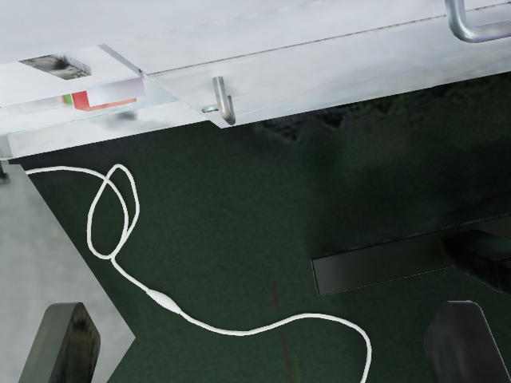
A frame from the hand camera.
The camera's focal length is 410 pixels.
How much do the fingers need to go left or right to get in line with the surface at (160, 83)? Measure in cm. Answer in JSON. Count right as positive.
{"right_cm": -6.8}
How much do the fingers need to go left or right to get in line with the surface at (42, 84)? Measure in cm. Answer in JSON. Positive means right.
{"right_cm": -12.1}
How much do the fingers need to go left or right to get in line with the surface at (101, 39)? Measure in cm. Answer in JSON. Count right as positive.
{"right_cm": -3.9}
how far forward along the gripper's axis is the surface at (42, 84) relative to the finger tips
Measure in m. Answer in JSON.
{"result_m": 0.143}
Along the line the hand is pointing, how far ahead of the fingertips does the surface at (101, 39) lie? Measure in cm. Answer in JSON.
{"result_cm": 3.0}
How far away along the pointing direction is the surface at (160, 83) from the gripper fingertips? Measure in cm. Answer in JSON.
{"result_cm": 19.5}
